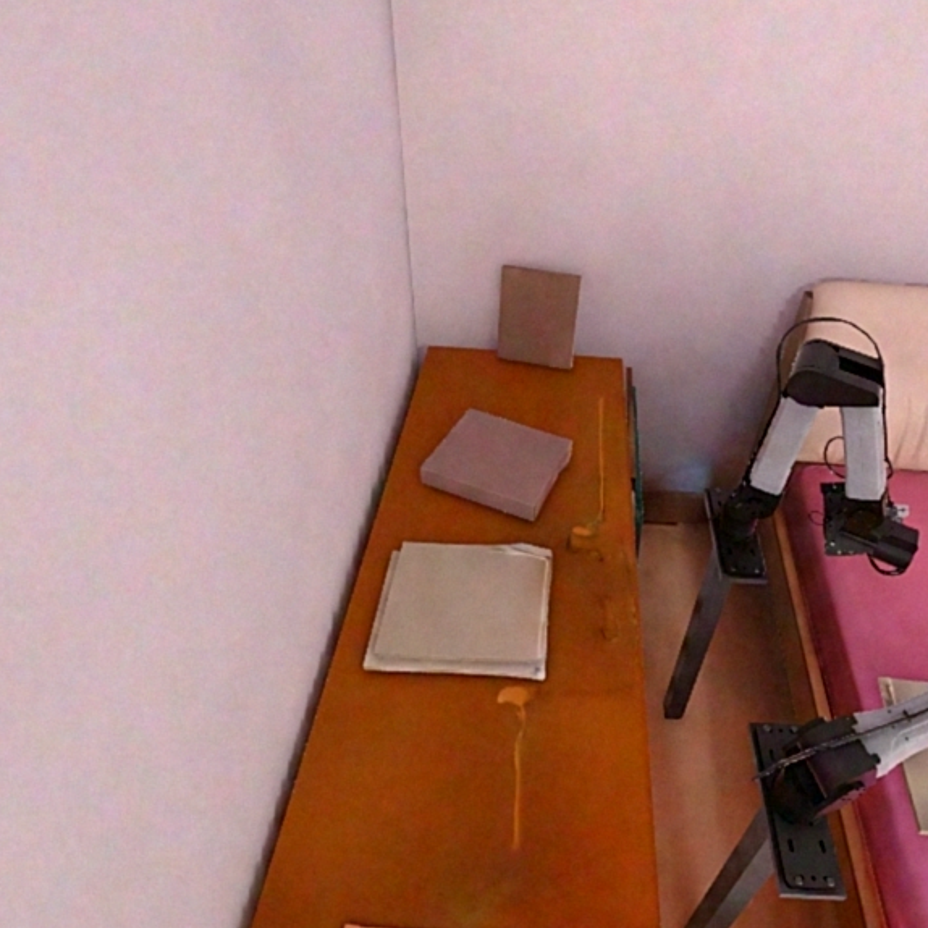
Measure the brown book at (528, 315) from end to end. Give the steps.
True span ~ 18.6 cm
Edge pixels: (499, 312), (576, 321)
Apparent span = sqrt((576 - 499)**2 + (321 - 312)**2) = 78 px
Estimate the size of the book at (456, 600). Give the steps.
True span ~ 26.3 cm
Edge pixels: (388, 598), (547, 604)
Apparent span = sqrt((547 - 388)**2 + (604 - 598)**2) = 159 px
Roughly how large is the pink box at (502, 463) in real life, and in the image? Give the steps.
True span ~ 24.9 cm
Edge pixels: (440, 443), (554, 481)
Apparent span = sqrt((554 - 440)**2 + (481 - 443)**2) = 120 px
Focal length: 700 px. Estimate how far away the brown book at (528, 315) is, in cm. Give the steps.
Depth = focal length * true span / apparent span = 700 * 18.6 / 78 = 166.9 cm
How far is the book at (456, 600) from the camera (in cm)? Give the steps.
Depth = focal length * true span / apparent span = 700 * 26.3 / 159 = 115.8 cm
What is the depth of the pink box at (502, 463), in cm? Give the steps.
Depth = focal length * true span / apparent span = 700 * 24.9 / 120 = 145.2 cm
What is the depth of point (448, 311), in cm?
171.4
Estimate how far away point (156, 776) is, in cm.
62.8
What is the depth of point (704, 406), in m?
1.894
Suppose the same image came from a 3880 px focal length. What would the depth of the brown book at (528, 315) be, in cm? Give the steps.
Depth = focal length * true span / apparent span = 3880 * 18.6 / 78 = 925.2 cm
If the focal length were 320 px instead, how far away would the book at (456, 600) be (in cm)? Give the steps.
Depth = focal length * true span / apparent span = 320 * 26.3 / 159 = 52.9 cm
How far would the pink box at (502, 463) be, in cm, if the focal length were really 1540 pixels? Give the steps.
Depth = focal length * true span / apparent span = 1540 * 24.9 / 120 = 319.6 cm
